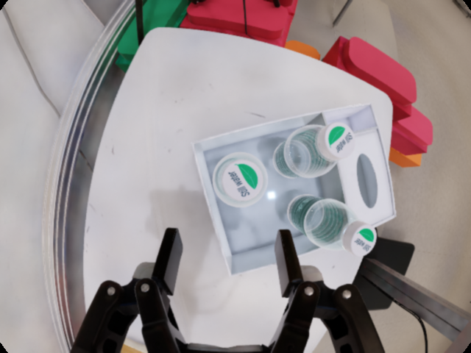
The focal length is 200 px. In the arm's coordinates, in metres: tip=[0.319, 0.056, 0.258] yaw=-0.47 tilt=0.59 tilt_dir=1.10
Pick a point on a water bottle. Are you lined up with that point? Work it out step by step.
Water bottle: pixel (313, 221)
Where the gripper would land: (232, 199)
Gap right in the picture ≈ 0.094 m
Gap up in the picture ≈ -0.014 m
Picture right, in the arm's axes = (cos(yaw), sin(yaw)) = (cos(-0.47), sin(-0.47)) = (0.892, -0.453)
Picture up, in the arm's axes = (-sin(yaw), cos(yaw)) = (0.453, 0.892)
Move = gap right × picture right + gap up × picture up = 0.094 × (0.892, -0.453) + (-0.014) × (0.453, 0.892) = (0.078, -0.055) m
New position = tip + move = (0.319, 0.056) + (0.078, -0.055) = (0.397, 0.001) m
Length of the move = √(0.078² + (-0.055)²) = 0.095 m
Lined up (within 0.02 m)? 0.095 ≥ 0.02, so no
